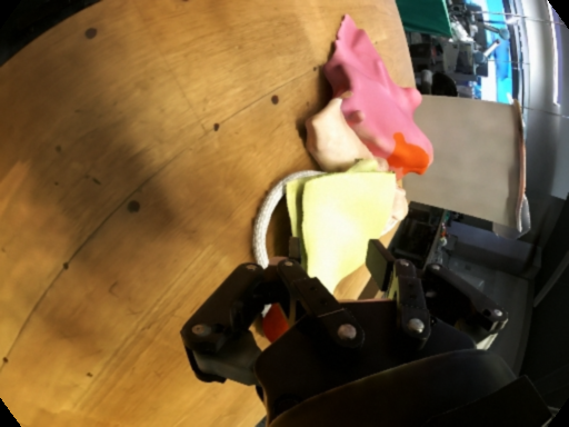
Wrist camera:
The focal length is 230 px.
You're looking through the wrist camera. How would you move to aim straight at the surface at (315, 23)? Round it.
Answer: 0 cm left / 23 cm up
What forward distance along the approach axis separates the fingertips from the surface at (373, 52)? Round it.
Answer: 17 cm
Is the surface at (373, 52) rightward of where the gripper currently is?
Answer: Yep
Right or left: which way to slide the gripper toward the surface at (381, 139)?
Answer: Right
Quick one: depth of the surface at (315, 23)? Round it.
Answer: 22 cm
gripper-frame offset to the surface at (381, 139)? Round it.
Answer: 7 cm right / 8 cm up / 10 cm forward
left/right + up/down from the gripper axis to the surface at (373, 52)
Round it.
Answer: 9 cm right / 22 cm up
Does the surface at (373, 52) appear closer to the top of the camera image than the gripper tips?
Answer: Yep
